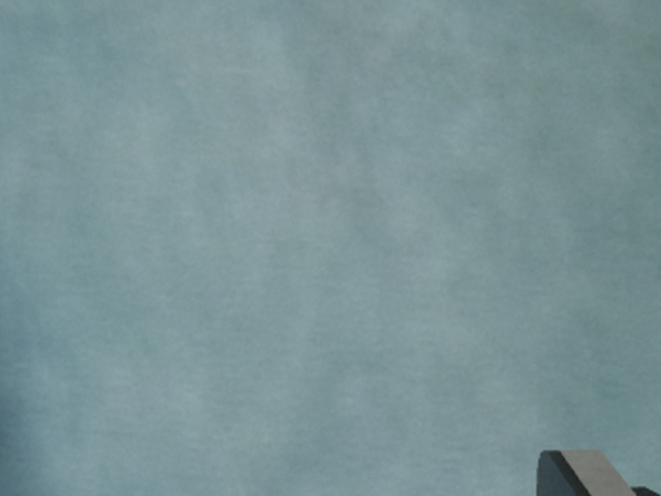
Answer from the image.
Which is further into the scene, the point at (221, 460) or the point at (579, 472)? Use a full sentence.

In terms of distance to the camera, between the point at (221, 460) and the point at (579, 472) the larger belongs to the point at (221, 460).

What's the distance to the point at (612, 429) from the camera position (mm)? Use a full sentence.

The distance from the camera to the point at (612, 429) comes out to 311 millimetres.

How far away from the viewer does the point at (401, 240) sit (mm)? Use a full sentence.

Seen from the camera, the point at (401, 240) lies at a depth of 297 millimetres.

